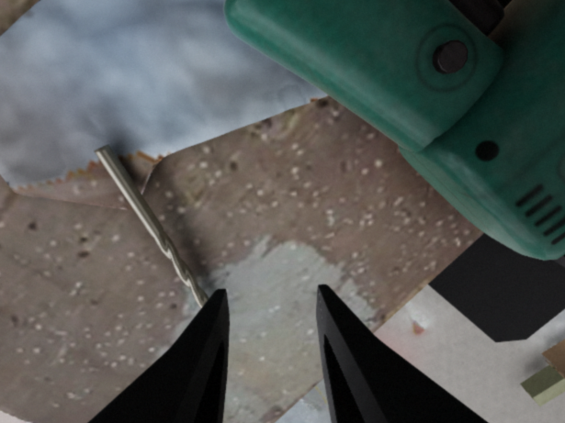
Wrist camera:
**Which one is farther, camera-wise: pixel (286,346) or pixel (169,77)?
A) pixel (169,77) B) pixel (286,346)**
B

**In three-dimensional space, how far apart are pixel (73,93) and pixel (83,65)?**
1.1 centimeters.

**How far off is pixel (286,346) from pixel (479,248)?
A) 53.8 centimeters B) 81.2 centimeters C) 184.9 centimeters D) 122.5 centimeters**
B

